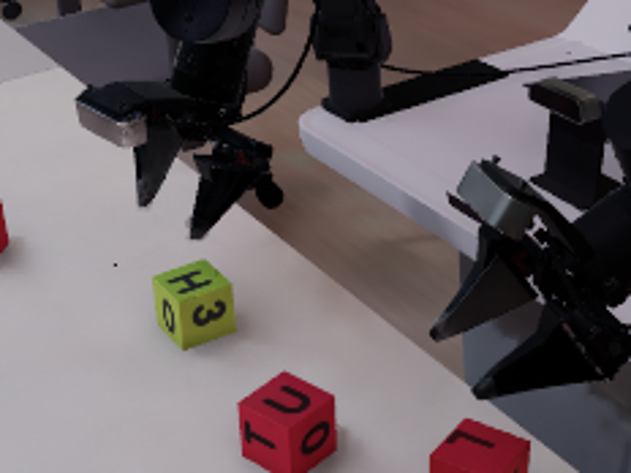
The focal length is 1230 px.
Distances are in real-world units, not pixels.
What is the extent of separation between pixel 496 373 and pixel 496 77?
0.789 m

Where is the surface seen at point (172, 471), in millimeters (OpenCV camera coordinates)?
(-105, 173, 895)

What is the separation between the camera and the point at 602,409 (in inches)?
51.39

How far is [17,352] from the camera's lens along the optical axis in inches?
40.93

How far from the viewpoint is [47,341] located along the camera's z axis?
1.053m

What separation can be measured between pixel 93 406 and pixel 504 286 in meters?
0.339

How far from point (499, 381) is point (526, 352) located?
3.0cm

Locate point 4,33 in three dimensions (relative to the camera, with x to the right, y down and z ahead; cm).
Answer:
(-44.0, -28.5, 174.0)

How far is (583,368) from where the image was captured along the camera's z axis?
31.07 inches

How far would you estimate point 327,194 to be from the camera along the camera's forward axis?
2893 mm

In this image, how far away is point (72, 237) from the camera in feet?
3.979

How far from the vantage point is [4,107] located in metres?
1.509

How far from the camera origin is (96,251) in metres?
1.187

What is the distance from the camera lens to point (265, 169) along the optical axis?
0.981 metres

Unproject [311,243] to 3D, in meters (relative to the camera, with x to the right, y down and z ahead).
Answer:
(-0.009, 0.016, 2.695)
